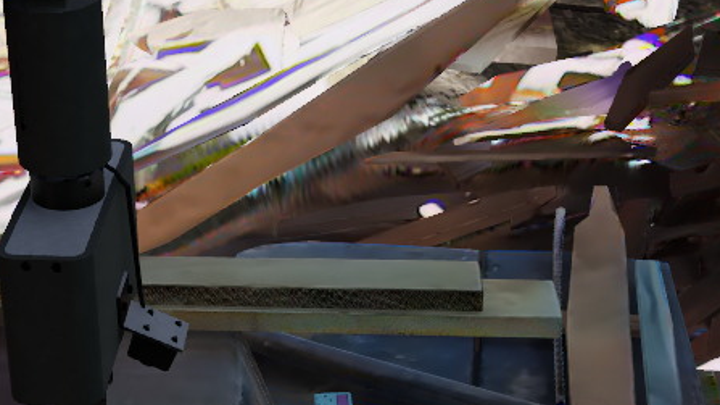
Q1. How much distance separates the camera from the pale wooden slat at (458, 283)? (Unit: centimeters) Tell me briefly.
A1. Estimated at 97.3 centimeters.

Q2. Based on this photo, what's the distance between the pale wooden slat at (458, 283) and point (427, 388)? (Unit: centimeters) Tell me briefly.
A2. About 19.9 centimeters.

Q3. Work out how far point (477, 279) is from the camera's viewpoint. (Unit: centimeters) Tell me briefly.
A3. Close to 97.7 centimeters.

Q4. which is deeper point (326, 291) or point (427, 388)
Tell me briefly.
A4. point (427, 388)

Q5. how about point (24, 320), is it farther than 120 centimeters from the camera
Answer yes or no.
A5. no

